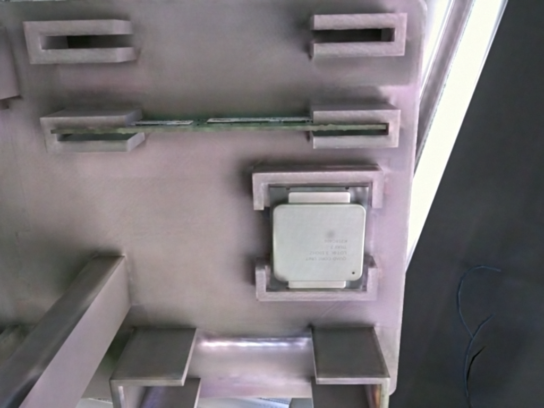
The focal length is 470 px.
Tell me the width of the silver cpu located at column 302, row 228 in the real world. ~0.043 meters.
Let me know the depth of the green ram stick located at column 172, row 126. ~0.193 meters.
